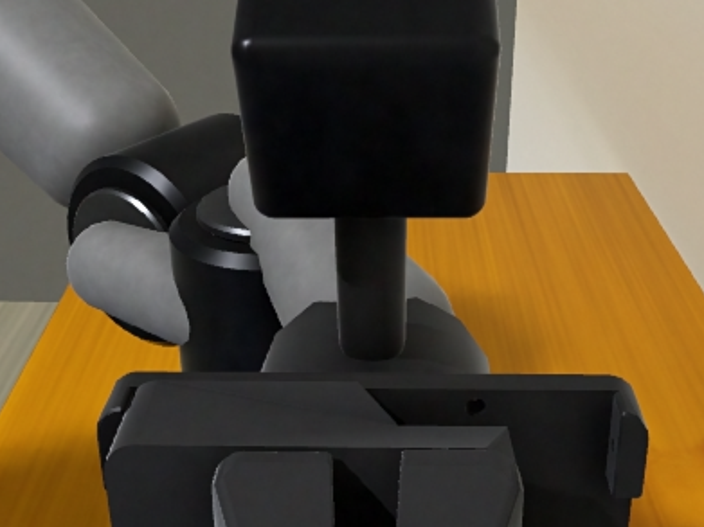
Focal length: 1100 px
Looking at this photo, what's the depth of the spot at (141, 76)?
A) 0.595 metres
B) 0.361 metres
B)
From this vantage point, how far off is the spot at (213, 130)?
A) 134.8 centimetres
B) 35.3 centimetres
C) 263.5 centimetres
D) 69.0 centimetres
B)
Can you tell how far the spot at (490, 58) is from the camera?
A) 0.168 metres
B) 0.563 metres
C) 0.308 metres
A)
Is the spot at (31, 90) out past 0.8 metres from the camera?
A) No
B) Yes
A)
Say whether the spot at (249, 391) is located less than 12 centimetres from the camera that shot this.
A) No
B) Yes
A)
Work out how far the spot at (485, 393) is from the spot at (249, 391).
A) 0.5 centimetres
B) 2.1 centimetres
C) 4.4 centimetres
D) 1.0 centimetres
C)
